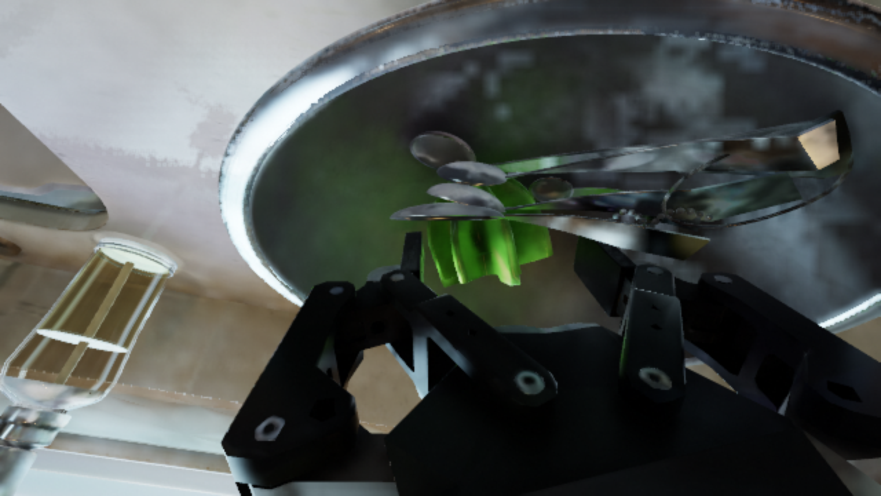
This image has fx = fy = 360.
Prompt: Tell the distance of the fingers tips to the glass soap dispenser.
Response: 0.330 metres

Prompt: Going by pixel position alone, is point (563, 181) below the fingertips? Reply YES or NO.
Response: NO

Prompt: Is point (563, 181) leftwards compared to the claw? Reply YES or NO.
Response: NO

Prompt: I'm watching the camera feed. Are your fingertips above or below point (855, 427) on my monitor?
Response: above

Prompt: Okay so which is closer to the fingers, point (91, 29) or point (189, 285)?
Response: point (91, 29)

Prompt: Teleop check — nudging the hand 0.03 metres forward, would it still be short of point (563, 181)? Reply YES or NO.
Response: NO

